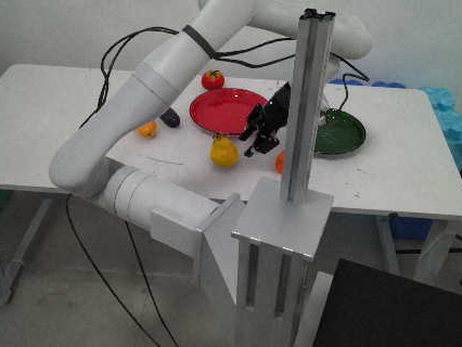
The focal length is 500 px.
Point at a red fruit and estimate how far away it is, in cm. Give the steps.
Position in the image: (212, 76)
Opposite edges: (200, 80), (224, 80)
Apparent size = 224 - 200 = 24 px
Real size ≈ 7.5 cm
Distance = focal length · real size / apparent size = 500 · 7.5 / 24 = 156.2 cm
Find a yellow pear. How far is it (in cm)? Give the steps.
Position in the image: (222, 152)
Opposite edges: (213, 140), (233, 164)
Apparent size = √((233 - 213)² + (164 - 140)²) = 31 px
Real size ≈ 8.1 cm
Distance = focal length · real size / apparent size = 500 · 8.1 / 31 = 130.6 cm
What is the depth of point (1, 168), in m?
1.282
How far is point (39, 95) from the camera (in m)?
1.548
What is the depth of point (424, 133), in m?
1.478
